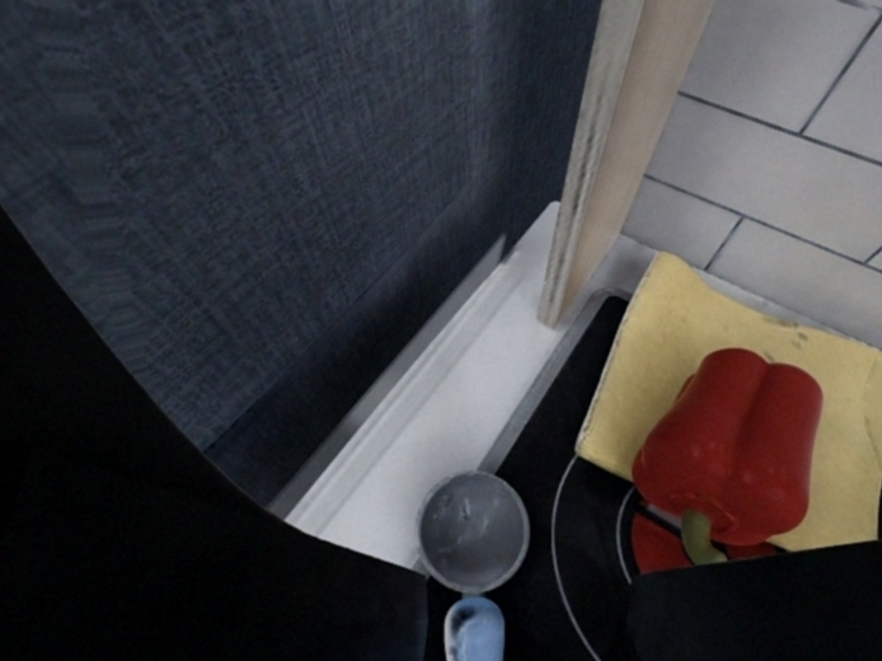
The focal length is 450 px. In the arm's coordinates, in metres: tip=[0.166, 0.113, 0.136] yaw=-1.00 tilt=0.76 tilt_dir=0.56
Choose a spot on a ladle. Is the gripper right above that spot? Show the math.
Ladle: at (468, 539)
Going straight down, the gripper lands at: (503, 603)
Error right in the image ~ -0.012 m
Error up in the image ~ 0.020 m
Image right, in the arm's axes = (cos(yaw), sin(yaw)) = (cos(-1.00), sin(-1.00)) = (0.540, -0.841)
Image up, in the arm's axes = (-sin(yaw), cos(yaw)) = (0.841, 0.540)
Move = error right * image right + error up * image up = -0.012 * (0.540, -0.841) + 0.020 * (0.841, 0.540) = (0.010, 0.021) m
Goal = tip + move = (0.166, 0.113) + (0.010, 0.021) = (0.176, 0.134) m
Length of the move = sqrt(0.010**2 + 0.021**2) = 0.023 m
Lined up (within 0.02 m)? 0.023 >= 0.02, so no
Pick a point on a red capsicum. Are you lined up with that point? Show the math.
Red capsicum: at (763, 483)
Going straight down, the gripper lands at: (503, 603)
Error right in the image ~ 0.066 m
Error up in the image ~ 0.028 m
Image right, in the arm's axes = (cos(yaw), sin(yaw)) = (cos(-1.00), sin(-1.00)) = (0.540, -0.841)
Image up, in the arm's axes = (-sin(yaw), cos(yaw)) = (0.841, 0.540)
Move = error right * image right + error up * image up = 0.066 * (0.540, -0.841) + 0.028 * (0.841, 0.540) = (0.059, -0.040) m
Goal = tip + move = (0.166, 0.113) + (0.059, -0.040) = (0.225, 0.073) m
Length of the move = sqrt(0.059**2 + (-0.040)**2) = 0.071 m
Lined up (within 0.02 m)? 0.071 >= 0.02, so no
